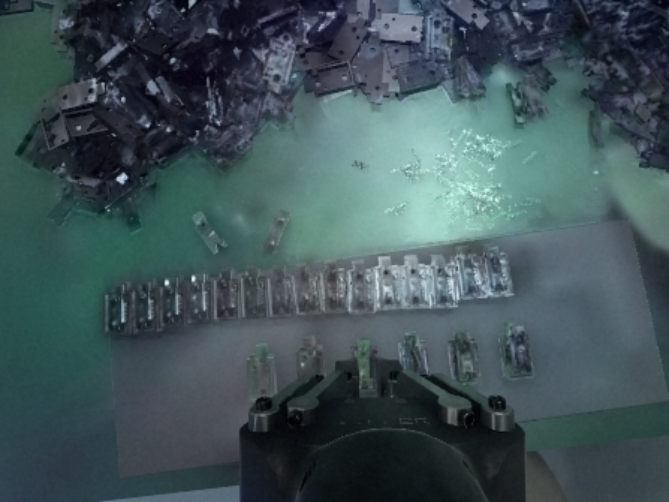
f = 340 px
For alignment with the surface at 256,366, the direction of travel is left.
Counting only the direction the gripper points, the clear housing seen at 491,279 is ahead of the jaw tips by 0.009 m.
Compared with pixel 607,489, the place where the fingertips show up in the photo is higher.
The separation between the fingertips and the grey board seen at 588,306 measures 0.164 m.
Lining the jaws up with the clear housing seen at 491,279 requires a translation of 0.089 m right and 0.054 m up.
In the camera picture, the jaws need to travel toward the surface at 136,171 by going up.
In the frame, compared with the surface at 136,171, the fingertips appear lower.
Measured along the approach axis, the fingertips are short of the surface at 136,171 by 0.016 m.
